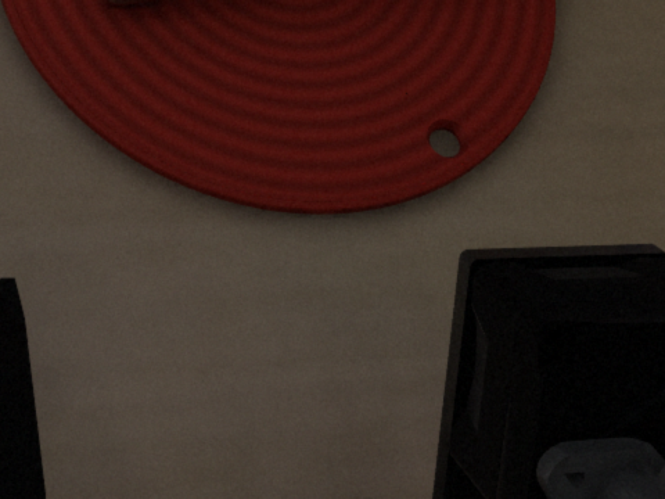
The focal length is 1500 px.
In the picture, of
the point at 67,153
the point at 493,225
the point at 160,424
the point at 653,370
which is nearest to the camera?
the point at 653,370

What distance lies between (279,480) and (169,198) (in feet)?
0.28

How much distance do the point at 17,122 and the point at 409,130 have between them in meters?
0.11

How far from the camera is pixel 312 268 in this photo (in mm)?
421

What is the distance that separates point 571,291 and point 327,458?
0.809 ft

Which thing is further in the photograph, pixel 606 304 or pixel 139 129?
pixel 139 129

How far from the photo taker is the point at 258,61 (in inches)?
17.36

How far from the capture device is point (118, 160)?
0.42 m

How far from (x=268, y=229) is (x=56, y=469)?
9.2 cm

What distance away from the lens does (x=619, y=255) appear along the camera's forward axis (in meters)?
0.17

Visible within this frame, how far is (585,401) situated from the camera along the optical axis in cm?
15.1

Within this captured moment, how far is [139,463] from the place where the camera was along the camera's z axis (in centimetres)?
38.3

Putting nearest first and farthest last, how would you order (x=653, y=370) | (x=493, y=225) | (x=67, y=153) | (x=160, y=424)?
(x=653, y=370), (x=160, y=424), (x=67, y=153), (x=493, y=225)

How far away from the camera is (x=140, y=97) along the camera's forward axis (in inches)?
16.73

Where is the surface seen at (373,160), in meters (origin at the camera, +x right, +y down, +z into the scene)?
(0.012, -0.026, 0.437)

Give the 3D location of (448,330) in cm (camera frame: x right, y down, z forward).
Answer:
(3.3, 2.3, 42.4)

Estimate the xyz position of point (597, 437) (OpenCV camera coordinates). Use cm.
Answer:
(2.7, 1.9, 15.3)

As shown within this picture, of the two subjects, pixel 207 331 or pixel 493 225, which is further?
pixel 493 225

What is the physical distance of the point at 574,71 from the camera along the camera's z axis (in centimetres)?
47.6

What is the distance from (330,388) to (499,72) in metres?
0.12

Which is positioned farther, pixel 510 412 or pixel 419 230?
pixel 419 230

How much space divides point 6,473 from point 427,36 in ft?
0.91

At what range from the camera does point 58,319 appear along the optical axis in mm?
394
